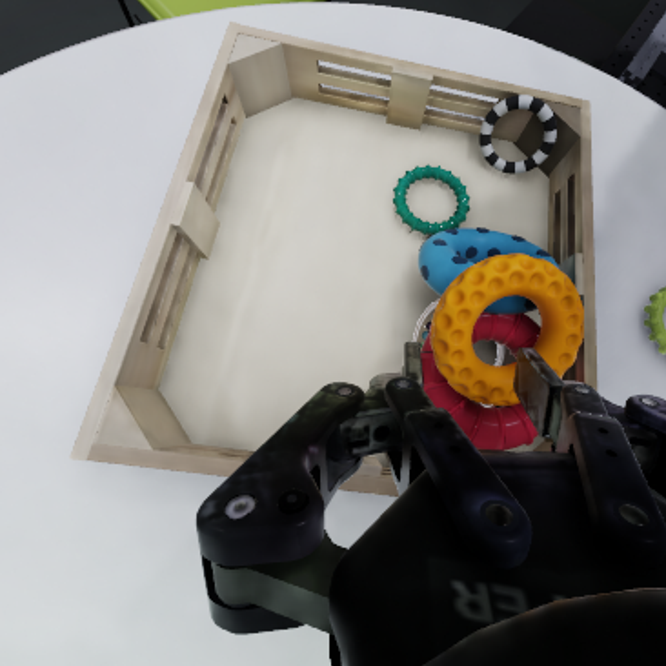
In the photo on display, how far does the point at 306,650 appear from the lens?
9.45 inches

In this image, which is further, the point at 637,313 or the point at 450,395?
the point at 637,313

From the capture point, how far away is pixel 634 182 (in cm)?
28.7

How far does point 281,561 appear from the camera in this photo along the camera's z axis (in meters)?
0.078

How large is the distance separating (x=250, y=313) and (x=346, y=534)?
0.160 metres

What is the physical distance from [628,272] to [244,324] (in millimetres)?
314

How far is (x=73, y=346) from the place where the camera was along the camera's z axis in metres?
0.289

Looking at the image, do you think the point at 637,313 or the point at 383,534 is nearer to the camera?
the point at 383,534

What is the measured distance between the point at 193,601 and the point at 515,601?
244 millimetres

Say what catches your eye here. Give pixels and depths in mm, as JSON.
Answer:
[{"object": "dark green ring", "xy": [397, 191], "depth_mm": 285}, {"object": "orange ring", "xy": [466, 312], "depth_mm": 182}, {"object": "light green ring", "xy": [657, 302], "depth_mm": 253}]

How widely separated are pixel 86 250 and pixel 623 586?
13.53 inches

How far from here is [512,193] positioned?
0.290 metres

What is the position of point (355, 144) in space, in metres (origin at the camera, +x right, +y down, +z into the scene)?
(0.027, -0.163, 0.308)

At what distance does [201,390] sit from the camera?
0.274 metres

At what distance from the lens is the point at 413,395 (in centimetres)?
11.4

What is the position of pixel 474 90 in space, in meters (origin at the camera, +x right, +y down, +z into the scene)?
(0.114, -0.191, 0.260)

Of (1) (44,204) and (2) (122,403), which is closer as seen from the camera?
(2) (122,403)

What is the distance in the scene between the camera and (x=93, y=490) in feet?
0.882
